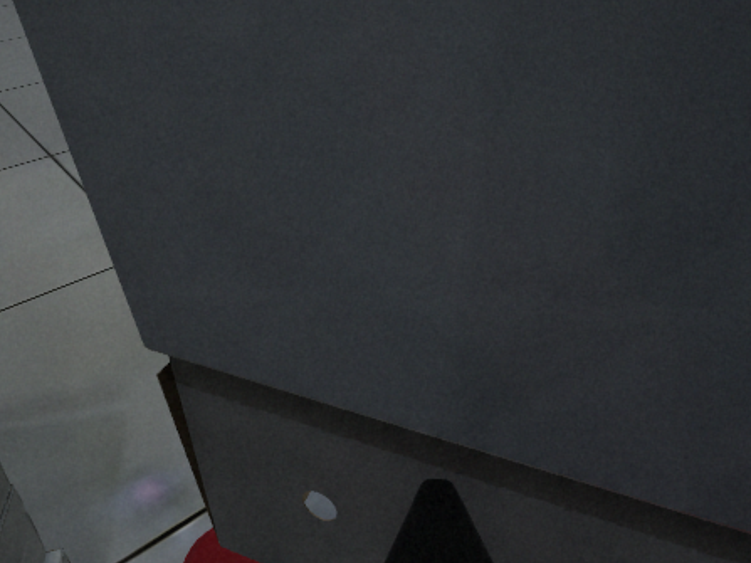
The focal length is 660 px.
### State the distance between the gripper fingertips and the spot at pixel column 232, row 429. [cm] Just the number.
6.2

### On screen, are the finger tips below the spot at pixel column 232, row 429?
yes

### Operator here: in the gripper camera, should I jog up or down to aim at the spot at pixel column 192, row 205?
up

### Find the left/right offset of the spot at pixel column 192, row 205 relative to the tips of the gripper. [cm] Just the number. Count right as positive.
-3.9

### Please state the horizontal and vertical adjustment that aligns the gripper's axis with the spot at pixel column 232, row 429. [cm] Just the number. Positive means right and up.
(-4.6, -1.5)

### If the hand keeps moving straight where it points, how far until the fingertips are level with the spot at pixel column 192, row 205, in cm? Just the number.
2.1

